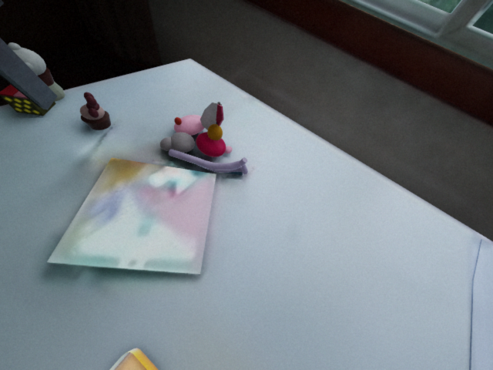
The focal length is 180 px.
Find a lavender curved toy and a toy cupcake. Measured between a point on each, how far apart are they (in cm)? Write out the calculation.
Lavender curved toy: at (219, 167), depth ~ 24.1 cm
Toy cupcake: at (92, 112), depth ~ 23.1 cm
Offset across the image ~ 17.9 cm
Depth offset = 24.1 - 23.1 = 1.0 cm
Straight-line distance = sqrt(offset across the image**2 + depth offset**2) = sqrt(17.9**2 + 1.0**2) = 17.9 cm
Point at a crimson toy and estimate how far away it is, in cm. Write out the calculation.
Location: (215, 146)
Edge pixels: (207, 106), (212, 157)
Size in pixels = sqrt((212 - 207)**2 + (157 - 106)**2) = 51 px
True size ~ 7.0 cm
Depth = focal length * true size / size in pixels = 180 * 7.0 / 51 = 24.7 cm
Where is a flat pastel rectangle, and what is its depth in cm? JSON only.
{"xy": [142, 231], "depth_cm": 18.7}
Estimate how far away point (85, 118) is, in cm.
24.0
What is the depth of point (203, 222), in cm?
20.7
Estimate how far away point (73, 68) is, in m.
1.421
